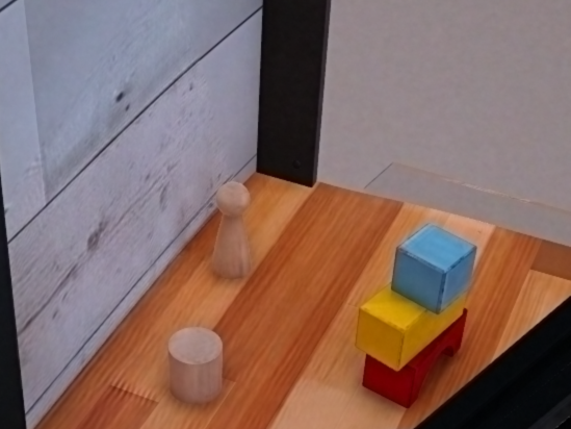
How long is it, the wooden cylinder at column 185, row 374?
1.6 inches
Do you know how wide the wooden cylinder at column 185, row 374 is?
1.1 inches
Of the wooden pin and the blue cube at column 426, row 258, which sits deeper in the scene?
the wooden pin
